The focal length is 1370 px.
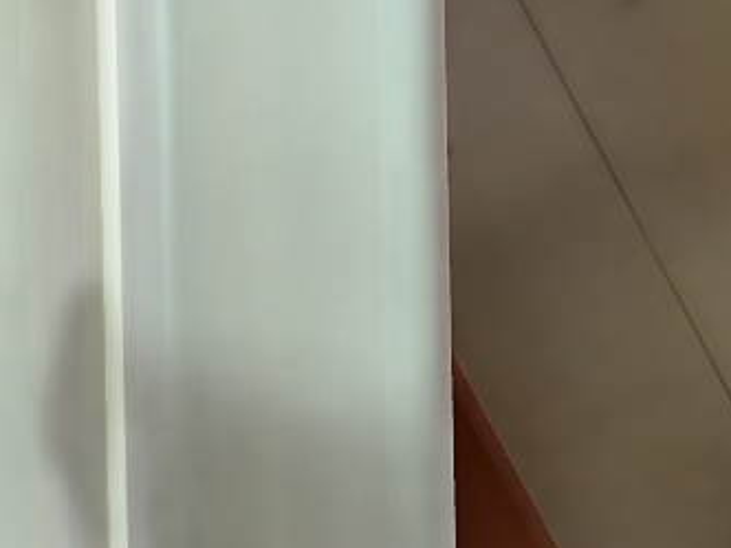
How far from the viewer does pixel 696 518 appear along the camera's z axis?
62.8 cm

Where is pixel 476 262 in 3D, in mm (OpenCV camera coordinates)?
(50, -5, 616)

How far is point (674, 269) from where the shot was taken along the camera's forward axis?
2.034ft

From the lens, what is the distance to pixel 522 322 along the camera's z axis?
0.618 metres

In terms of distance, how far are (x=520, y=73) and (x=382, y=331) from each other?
1.855ft

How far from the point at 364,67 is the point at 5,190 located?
1.97 inches

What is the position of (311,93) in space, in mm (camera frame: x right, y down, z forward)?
(-2, -7, 57)

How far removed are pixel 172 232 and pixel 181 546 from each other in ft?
0.043

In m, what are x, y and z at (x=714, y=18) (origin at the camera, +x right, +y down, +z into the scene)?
(0.156, -0.114, 0.613)

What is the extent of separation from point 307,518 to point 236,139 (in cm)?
1.6

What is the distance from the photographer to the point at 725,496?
62.8 cm

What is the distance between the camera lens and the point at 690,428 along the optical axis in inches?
24.61

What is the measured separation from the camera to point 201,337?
5.7cm

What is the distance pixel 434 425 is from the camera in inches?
2.31

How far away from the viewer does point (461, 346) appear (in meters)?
0.618

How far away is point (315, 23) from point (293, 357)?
1.4 cm

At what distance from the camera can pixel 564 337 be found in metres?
0.620
